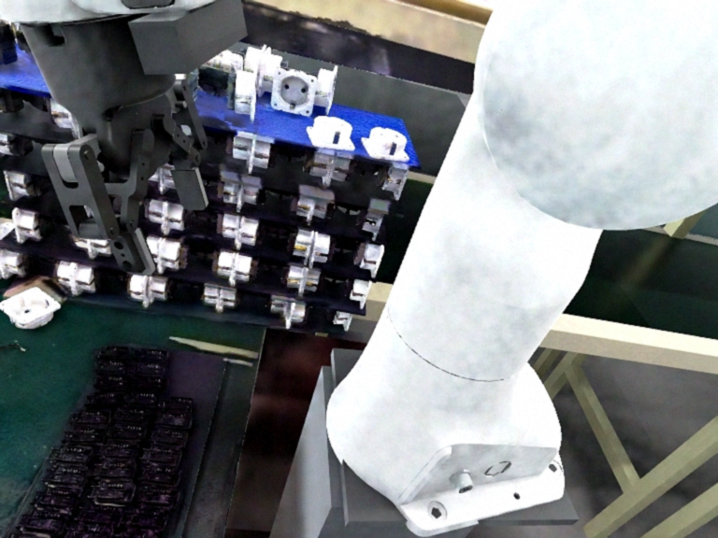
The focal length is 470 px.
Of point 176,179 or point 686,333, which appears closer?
point 176,179

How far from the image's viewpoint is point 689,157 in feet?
0.44

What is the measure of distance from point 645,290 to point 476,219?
87.7 centimetres

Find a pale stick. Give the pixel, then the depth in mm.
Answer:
(202, 345), 571 mm

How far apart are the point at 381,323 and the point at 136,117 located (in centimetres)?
22.0

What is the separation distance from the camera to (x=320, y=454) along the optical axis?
428 millimetres

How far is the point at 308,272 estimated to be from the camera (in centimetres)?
58.6

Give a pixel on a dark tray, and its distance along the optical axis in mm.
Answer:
(187,375), 532 mm

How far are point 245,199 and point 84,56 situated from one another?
28.3 centimetres

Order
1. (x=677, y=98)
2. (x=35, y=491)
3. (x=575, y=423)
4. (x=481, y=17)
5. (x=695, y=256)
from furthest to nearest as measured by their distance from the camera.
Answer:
(x=575, y=423)
(x=695, y=256)
(x=481, y=17)
(x=35, y=491)
(x=677, y=98)

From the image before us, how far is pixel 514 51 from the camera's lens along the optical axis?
0.482 feet

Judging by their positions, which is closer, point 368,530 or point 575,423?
point 368,530

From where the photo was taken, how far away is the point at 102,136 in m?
0.28

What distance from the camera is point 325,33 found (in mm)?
559

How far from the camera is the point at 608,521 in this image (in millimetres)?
1274

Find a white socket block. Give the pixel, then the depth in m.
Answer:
[392,138], 0.512 m

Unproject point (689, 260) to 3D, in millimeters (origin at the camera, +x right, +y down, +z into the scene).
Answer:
(812, -22, 1144)

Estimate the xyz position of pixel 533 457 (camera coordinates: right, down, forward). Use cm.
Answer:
(14.3, 15.5, 38.3)

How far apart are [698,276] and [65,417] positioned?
4.112 ft

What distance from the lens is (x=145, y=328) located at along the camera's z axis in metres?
0.57
